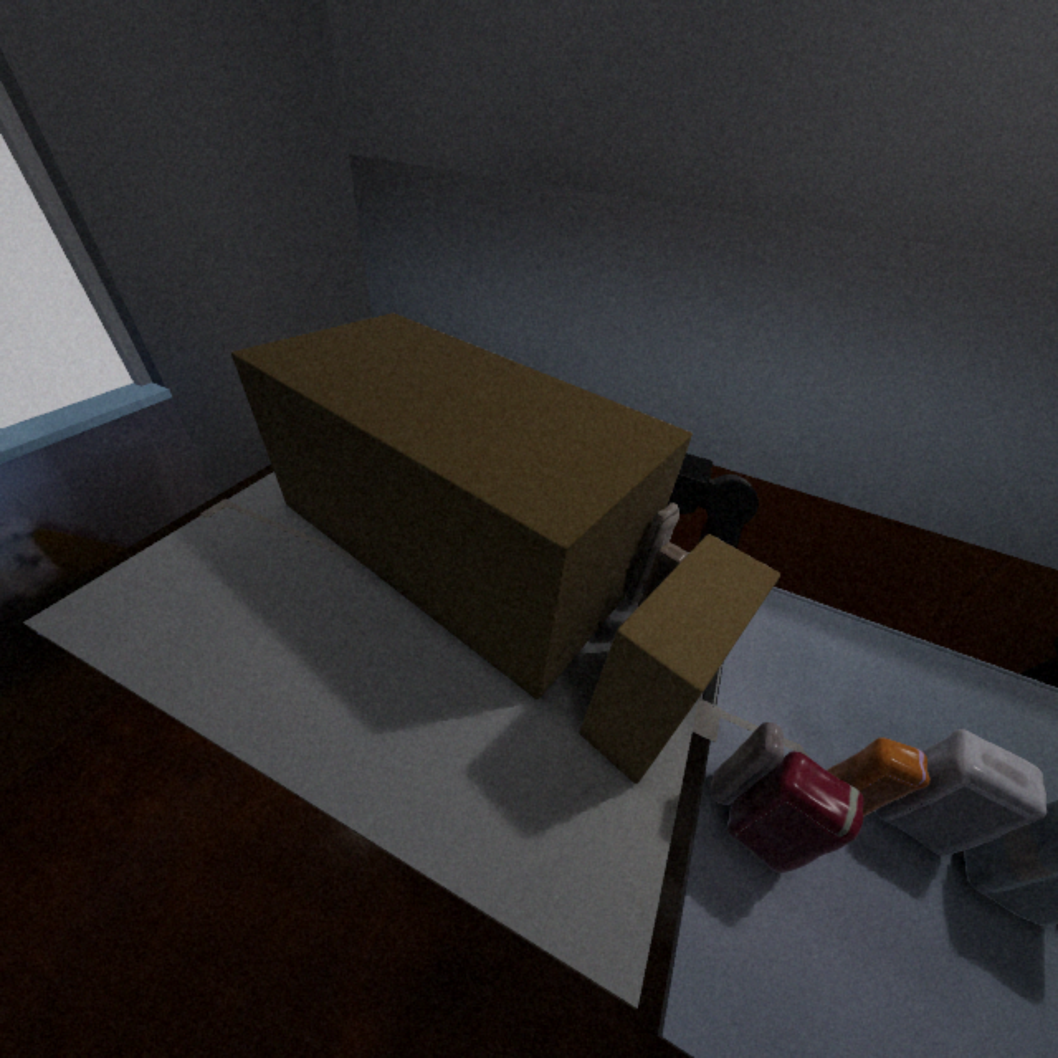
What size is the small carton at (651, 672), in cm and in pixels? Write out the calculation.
True size ~ 29.2 cm
Edge pixels: (597, 750), (737, 550)
Size in pixels = sqrt((737 - 597)**2 + (750 - 550)**2) = 244 px
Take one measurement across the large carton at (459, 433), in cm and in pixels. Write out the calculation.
True size ~ 40.7 cm
Edge pixels: (360, 562), (516, 362)
Size in pixels = sqrt((516 - 360)**2 + (562 - 362)**2) = 254 px
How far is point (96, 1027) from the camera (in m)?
1.208
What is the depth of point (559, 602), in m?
0.475
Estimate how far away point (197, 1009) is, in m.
1.246
